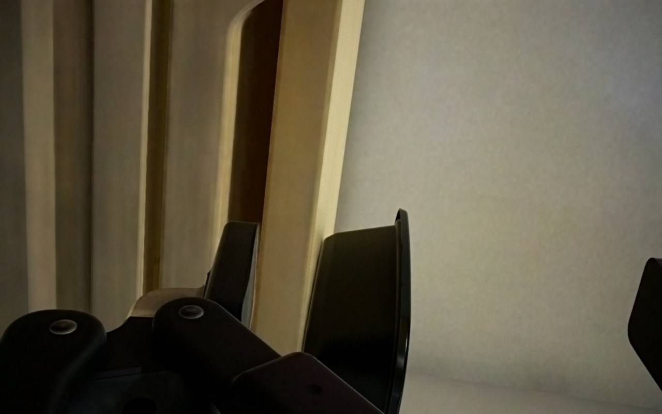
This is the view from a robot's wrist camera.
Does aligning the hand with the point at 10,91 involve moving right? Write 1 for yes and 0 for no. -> 0
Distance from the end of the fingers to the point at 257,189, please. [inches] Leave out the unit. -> 9.0
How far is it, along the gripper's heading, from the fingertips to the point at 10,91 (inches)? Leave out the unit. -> 3.6
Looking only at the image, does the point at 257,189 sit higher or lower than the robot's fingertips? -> higher
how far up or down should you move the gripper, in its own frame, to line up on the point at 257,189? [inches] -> 2.6 down
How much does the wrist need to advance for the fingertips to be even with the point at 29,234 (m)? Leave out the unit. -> 0.090
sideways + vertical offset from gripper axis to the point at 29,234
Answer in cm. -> 14.1 to the left, 3.8 down
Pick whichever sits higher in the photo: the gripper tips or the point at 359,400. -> the gripper tips
